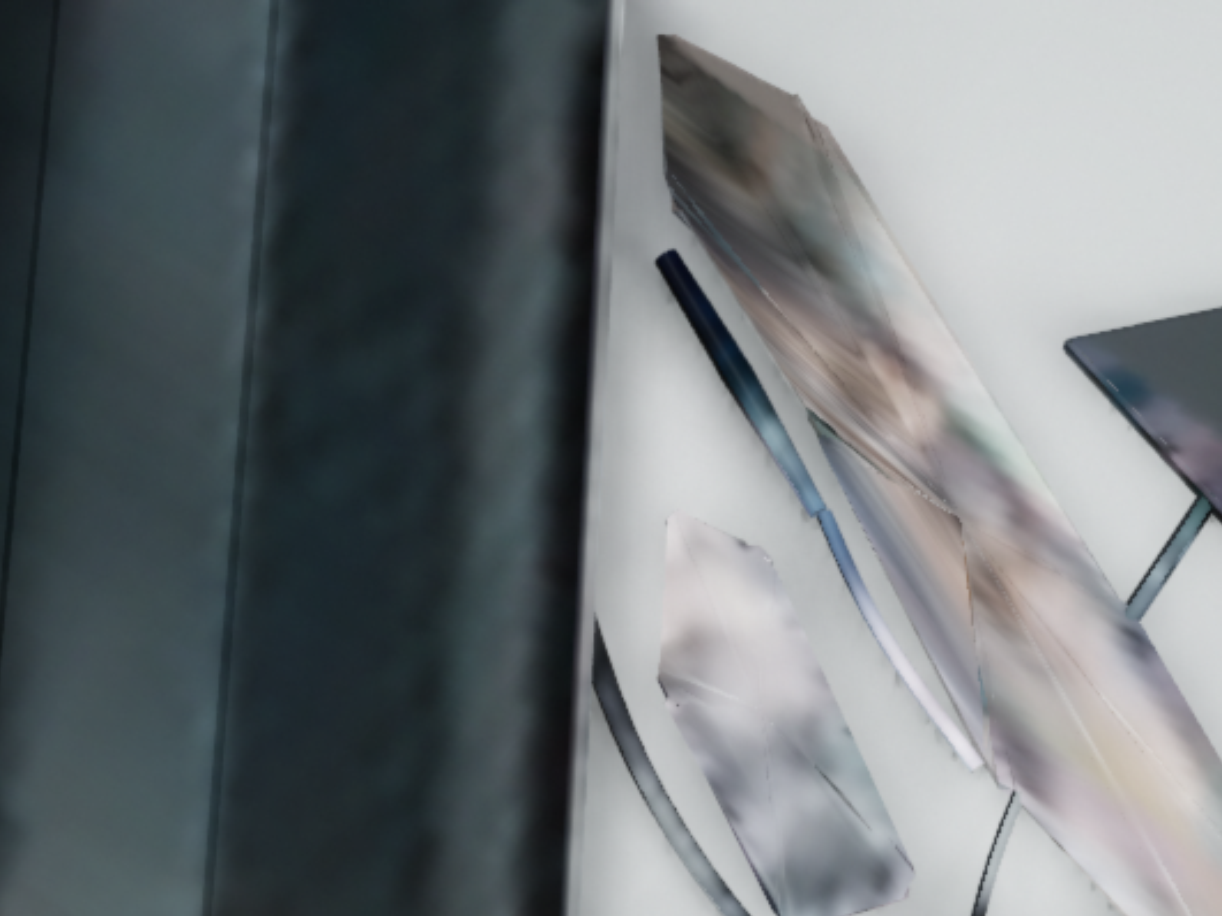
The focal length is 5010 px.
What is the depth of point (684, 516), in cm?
76.9
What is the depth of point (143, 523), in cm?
71.8
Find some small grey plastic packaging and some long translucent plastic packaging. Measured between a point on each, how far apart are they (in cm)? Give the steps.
Small grey plastic packaging: pixel (719, 663), depth ~ 76.3 cm
Long translucent plastic packaging: pixel (845, 291), depth ~ 77.8 cm
Offset in the image plane ~ 6.1 cm
Depth offset = 77.8 - 76.3 = 1.5 cm
Total distance = sqrt(offset in the image plane**2 + depth offset**2) = sqrt(6.1**2 + 1.5**2) = 6.3 cm
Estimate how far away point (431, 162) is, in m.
0.73
